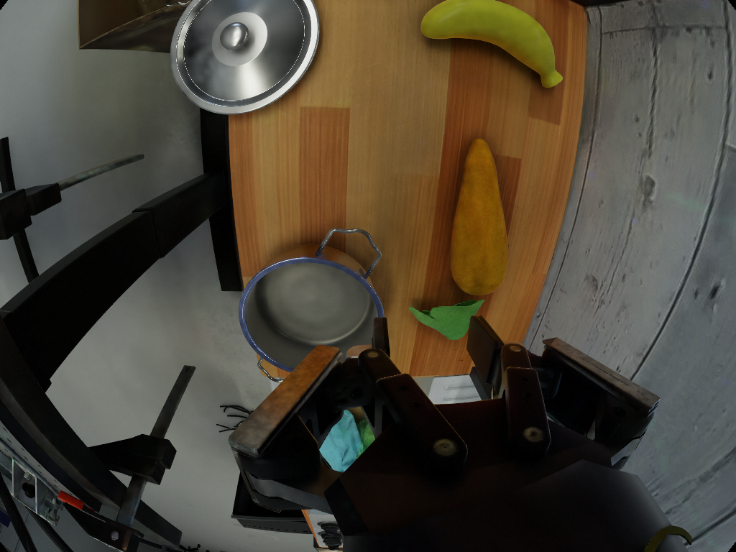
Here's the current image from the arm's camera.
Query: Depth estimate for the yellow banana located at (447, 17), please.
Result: The camera is 125 millimetres from the yellow banana located at (447, 17).
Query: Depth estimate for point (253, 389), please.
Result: The camera is 1073 millimetres from point (253, 389).
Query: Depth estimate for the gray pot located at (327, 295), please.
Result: The camera is 230 millimetres from the gray pot located at (327, 295).
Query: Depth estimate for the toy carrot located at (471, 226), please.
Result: The camera is 183 millimetres from the toy carrot located at (471, 226).
